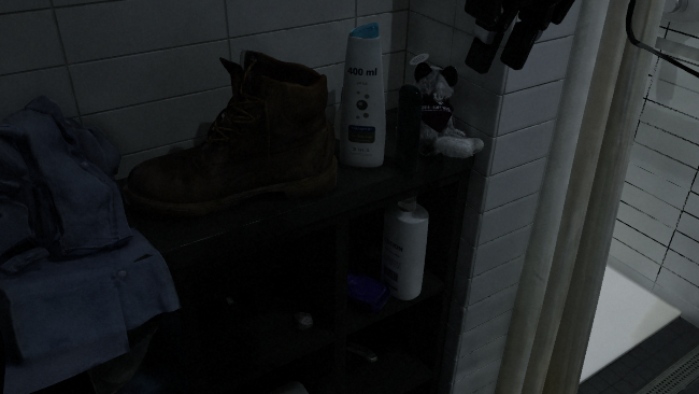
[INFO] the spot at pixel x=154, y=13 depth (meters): 0.856
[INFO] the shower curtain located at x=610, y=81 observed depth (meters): 1.069
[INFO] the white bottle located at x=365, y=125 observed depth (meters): 0.939
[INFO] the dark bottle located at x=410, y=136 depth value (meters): 0.931
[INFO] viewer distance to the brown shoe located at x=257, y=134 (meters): 0.807
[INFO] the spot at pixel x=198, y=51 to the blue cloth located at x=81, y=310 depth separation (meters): 0.180
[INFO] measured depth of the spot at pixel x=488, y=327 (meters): 1.288
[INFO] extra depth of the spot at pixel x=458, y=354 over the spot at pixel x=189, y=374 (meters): 0.354
